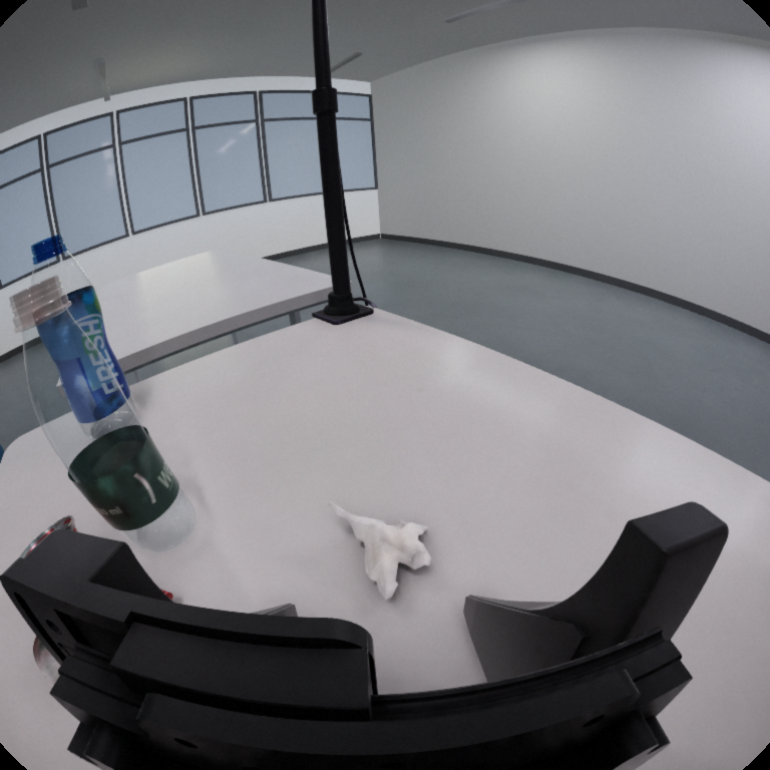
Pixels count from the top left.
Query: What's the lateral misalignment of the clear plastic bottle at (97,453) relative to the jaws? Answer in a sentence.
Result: The arm's lateral step to align the jaws with the clear plastic bottle at (97,453) is 5.5 inches to the left.
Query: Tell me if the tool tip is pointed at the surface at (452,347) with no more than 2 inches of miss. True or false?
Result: False
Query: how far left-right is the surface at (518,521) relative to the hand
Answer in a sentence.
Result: Lining my fingers up with the surface at (518,521) takes a sideways move of 3.6 inches to the right.
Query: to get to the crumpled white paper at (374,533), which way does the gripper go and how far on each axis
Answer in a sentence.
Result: Getting the fingertips onto the crumpled white paper at (374,533) requires moving 0.1 inches to the left, 0.2 inches up and 2.0 inches forward.
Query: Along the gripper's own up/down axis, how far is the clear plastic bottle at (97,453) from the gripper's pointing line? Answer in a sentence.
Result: The up/down move of the end effector in its own frame that lines it up with the clear plastic bottle at (97,453) is 2.4 inches up.
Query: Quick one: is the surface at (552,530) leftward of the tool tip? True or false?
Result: False
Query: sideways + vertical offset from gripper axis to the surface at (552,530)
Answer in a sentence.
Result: Aligning the claw with the surface at (552,530) in the end effector's frame takes 4.4 inches to the right and 0.4 inches down.
